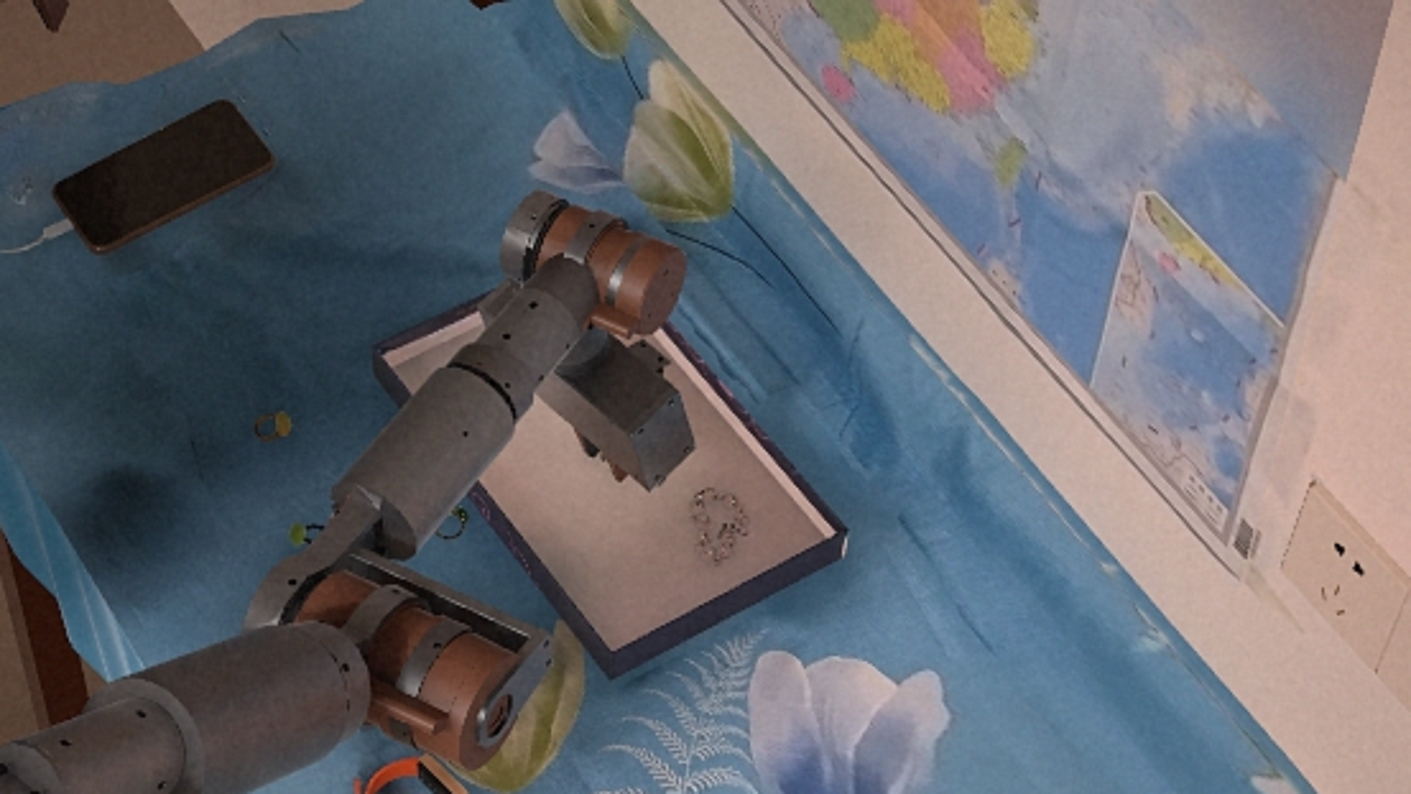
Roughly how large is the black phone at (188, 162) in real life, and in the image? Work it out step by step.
True span ≈ 15.6 cm
Edges: (71, 223), (253, 130)
Apparent span = √((253 − 71)² + (223 − 130)²) = 204 px
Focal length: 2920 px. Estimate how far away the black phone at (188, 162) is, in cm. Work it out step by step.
Distance from the camera = focal length × true span / apparent span = 2920 × 15.6 / 204 = 223.3 cm
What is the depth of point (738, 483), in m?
1.997
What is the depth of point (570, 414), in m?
1.908
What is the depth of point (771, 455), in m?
1.989
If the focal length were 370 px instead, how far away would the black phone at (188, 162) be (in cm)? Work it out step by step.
Distance from the camera = focal length × true span / apparent span = 370 × 15.6 / 204 = 28.3 cm
